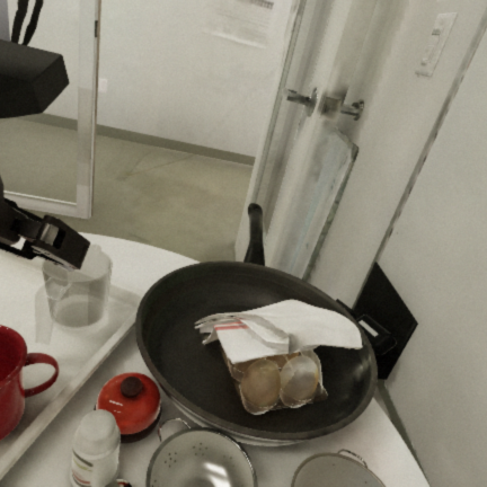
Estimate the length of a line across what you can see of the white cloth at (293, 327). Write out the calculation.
Real size ≈ 18.6 cm
Opposite edges: (208, 338), (351, 321)
Size in pixels = √((351 − 208)² + (338 − 321)²) = 144 px
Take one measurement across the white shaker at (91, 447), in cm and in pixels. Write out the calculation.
Real size ≈ 3.9 cm
Opposite edges: (72, 447), (119, 449)
Size in pixels = √((119 − 72)² + (449 − 447)²) = 47 px
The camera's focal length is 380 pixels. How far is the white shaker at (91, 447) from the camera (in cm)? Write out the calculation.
Distance = focal length × real size ÷ size in pixels = 380 × 3.9 ÷ 47 = 31.5 cm
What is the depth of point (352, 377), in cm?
50.6
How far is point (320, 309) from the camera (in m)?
0.530
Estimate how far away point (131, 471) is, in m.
0.364
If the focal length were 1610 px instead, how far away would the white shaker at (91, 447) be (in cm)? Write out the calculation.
Distance = focal length × real size ÷ size in pixels = 1610 × 3.9 ÷ 47 = 133.6 cm
